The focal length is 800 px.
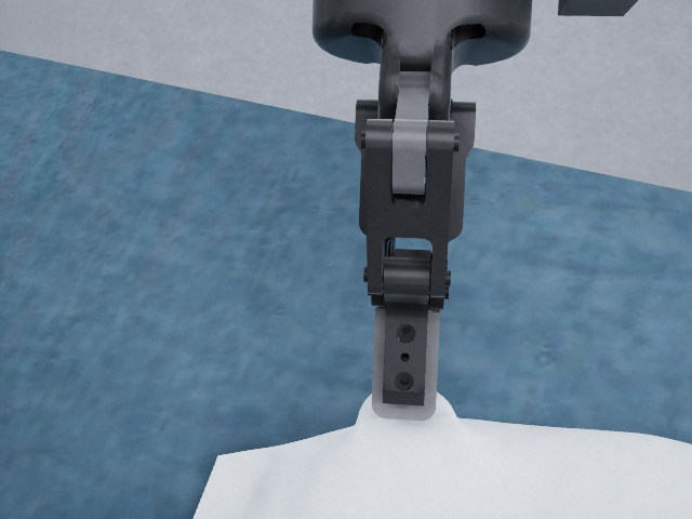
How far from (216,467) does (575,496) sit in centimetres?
14.0

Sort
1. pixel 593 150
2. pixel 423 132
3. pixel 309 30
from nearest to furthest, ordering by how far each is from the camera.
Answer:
pixel 423 132
pixel 593 150
pixel 309 30

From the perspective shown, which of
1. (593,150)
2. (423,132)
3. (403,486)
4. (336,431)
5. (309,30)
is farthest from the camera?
(309,30)

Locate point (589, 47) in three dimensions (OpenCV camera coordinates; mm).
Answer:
(445, -387, 1461)

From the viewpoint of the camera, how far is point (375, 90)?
1.441 m

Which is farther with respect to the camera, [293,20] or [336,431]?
[293,20]

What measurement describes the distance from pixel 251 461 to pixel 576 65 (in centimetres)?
128.1

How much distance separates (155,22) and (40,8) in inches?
9.83

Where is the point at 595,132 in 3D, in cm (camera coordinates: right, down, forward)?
(42.2, -21.5, 135.7)

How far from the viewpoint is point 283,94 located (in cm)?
145.0

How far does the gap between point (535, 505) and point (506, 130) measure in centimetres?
115.9

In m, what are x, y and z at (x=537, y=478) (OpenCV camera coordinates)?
(0.067, 0.076, 0.279)

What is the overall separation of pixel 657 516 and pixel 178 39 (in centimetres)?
143.5

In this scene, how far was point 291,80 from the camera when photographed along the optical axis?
1467 millimetres

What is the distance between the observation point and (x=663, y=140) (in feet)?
4.394

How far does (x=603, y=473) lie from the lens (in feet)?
0.918

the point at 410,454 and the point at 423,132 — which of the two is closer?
the point at 423,132

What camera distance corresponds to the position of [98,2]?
161.5cm

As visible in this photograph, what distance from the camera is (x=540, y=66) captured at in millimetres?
1444

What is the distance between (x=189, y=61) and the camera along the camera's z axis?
1.511 m

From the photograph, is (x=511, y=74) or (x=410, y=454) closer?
(x=410, y=454)

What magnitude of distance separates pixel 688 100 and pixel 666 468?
1246 millimetres

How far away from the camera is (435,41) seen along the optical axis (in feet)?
0.789
